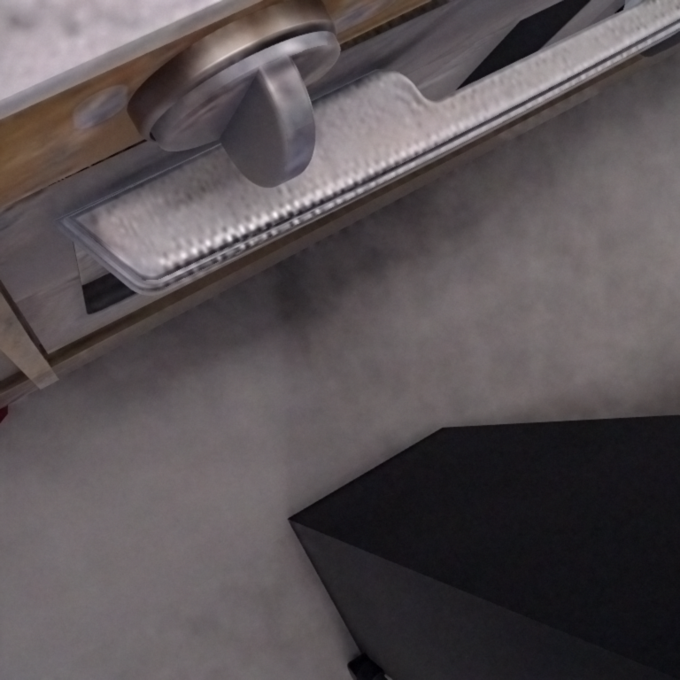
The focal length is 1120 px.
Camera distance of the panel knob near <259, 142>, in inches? That's 11.0 inches.
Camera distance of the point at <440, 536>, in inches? That's 20.7 inches.
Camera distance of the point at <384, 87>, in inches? That's 14.6 inches.
